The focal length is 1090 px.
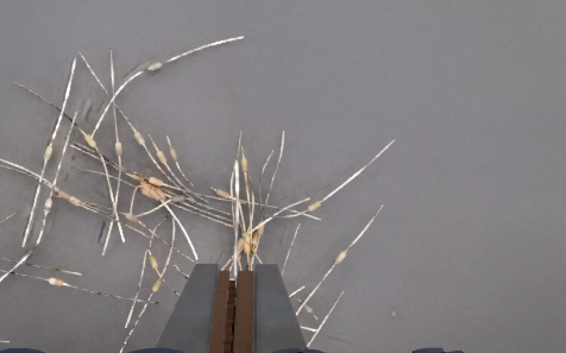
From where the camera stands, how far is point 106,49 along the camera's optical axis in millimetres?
318

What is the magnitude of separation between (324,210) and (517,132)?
61 millimetres

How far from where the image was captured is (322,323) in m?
0.311

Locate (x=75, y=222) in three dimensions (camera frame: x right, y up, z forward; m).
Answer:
(-0.061, -0.014, 0.316)

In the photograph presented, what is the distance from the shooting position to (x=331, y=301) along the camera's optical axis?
0.316 metres

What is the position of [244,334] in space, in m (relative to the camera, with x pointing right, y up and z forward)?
(-0.006, -0.024, 0.166)

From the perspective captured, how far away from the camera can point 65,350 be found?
0.315 metres

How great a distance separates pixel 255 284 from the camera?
18.8 centimetres

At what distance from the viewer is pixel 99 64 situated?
12.53 inches

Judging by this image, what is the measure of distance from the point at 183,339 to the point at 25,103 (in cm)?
17.3

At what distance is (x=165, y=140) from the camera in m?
0.318

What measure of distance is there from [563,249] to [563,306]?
16mm

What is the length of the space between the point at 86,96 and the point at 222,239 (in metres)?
0.058

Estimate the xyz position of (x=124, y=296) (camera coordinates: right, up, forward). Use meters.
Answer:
(-0.046, -0.035, 0.316)

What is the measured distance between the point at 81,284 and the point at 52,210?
2.3 cm

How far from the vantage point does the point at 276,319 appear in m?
0.170

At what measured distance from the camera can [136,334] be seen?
316mm
